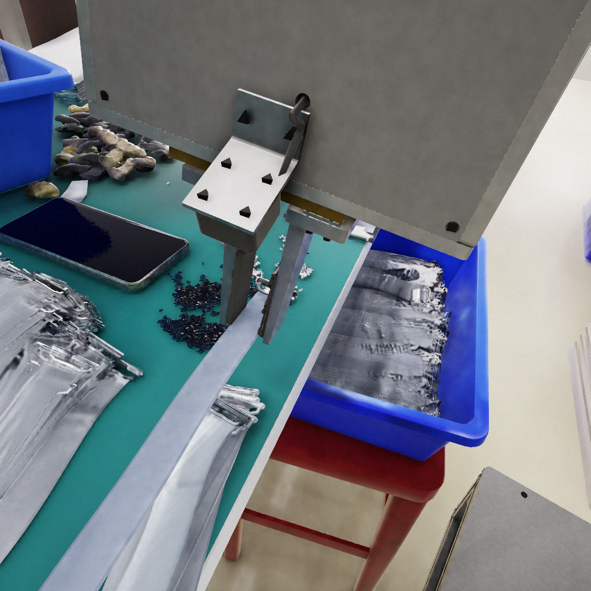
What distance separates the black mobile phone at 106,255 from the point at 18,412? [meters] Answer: 0.175 m.
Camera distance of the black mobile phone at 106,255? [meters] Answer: 0.395 m.
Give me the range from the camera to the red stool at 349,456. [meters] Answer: 0.562 m.
